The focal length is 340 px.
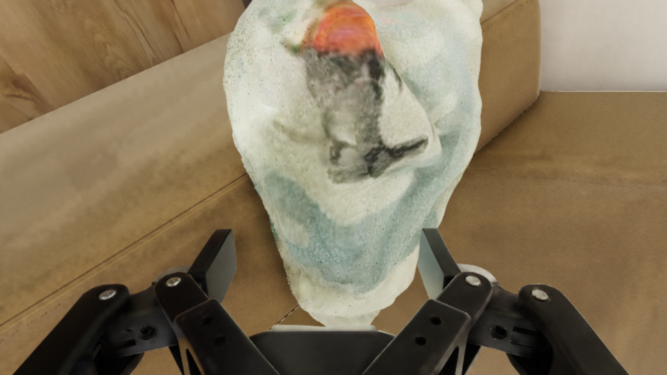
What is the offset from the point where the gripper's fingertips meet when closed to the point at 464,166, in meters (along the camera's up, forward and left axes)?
(0.035, 0.031, -0.080)

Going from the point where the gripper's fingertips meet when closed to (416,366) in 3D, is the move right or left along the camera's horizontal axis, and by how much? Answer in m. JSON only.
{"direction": "right", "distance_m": 0.021}

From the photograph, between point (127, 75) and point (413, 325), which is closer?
point (413, 325)

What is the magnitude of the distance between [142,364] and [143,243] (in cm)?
6.2

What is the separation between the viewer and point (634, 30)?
0.291m

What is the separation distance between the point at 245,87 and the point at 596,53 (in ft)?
1.114

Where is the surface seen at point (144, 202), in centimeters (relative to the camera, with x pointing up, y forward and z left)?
(-0.8, 18.3, 10.0)

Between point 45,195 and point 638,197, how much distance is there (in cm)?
39.7

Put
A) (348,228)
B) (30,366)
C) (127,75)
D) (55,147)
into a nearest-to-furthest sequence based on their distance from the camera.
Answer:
(30,366)
(348,228)
(55,147)
(127,75)

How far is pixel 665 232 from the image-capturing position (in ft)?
0.748

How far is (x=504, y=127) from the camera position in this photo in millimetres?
306

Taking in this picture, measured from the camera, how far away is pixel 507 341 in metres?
0.111

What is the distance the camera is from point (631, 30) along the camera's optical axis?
0.960ft

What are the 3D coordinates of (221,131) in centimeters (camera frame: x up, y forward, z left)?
(3.8, 23.3, 7.5)

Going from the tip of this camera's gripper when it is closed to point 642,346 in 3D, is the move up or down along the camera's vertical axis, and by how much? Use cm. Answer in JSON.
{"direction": "down", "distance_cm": 11.3}

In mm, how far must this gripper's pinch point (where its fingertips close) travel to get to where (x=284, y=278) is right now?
54

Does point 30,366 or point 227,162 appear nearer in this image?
point 30,366

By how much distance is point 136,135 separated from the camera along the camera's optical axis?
11.49 inches

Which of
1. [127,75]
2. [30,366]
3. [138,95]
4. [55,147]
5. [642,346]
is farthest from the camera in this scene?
[127,75]

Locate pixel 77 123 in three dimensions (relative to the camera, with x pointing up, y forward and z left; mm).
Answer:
(78, 417, 309)

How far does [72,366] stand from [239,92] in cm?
11.5

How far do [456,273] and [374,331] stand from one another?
4.2cm

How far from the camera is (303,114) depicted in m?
0.141

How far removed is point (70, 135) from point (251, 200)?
314 mm

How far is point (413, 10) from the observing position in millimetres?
170

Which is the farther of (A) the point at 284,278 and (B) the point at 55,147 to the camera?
(B) the point at 55,147

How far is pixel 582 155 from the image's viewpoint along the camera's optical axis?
24.8cm
